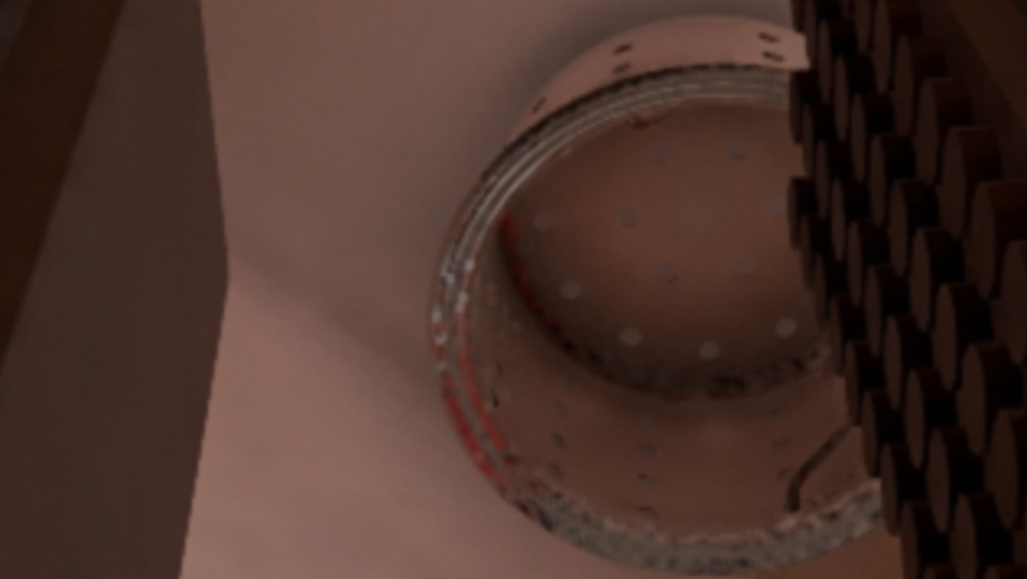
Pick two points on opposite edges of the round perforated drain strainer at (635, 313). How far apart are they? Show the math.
True size ~ 7.7 cm
Opposite edges: (591, 48), (680, 574)
Size in the image = sqrt((680 - 591)**2 + (574 - 48)**2) = 533 px
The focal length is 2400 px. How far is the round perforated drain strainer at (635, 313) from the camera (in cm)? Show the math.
Depth = focal length * true size / size in the image = 2400 * 7.7 / 533 = 34.7 cm
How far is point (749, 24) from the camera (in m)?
0.344
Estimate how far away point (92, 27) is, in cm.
7.5
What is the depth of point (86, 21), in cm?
7.6
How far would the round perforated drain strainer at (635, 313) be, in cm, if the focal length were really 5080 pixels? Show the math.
Depth = focal length * true size / size in the image = 5080 * 7.7 / 533 = 73.4 cm
